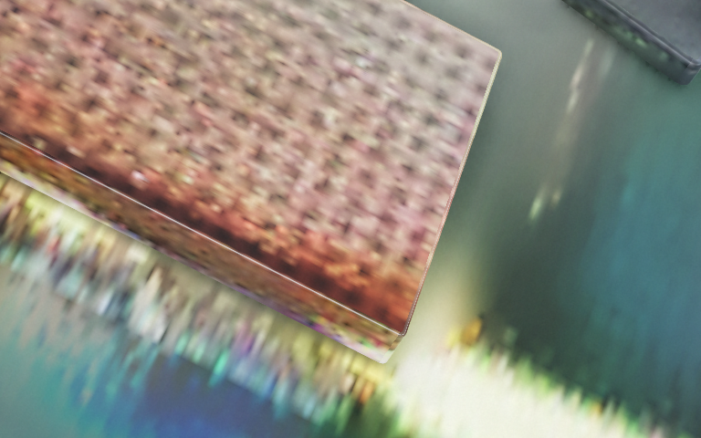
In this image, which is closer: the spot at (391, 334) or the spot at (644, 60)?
The spot at (391, 334).

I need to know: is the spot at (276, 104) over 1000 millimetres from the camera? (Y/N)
N.

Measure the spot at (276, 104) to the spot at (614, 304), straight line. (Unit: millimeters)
89 millimetres.

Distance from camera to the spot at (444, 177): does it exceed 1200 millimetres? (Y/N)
N.

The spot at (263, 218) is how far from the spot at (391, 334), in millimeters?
36 millimetres.

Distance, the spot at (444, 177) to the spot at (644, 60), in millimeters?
79 millimetres.

